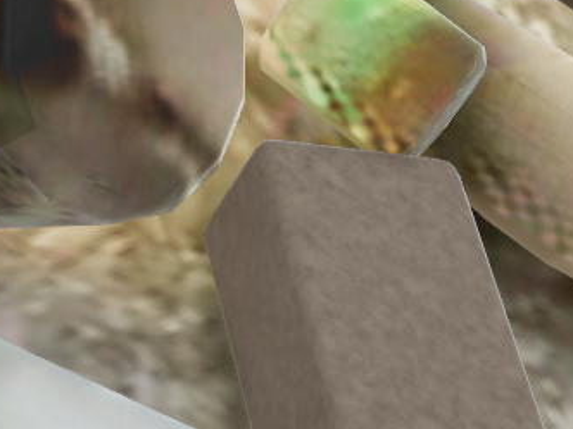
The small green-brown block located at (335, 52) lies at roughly 18 inches from the camera.
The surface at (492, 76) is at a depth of 19 inches.
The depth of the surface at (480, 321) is 17 inches.
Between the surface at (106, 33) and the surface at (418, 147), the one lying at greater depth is the surface at (418, 147).
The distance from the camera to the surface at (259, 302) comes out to 17 inches.
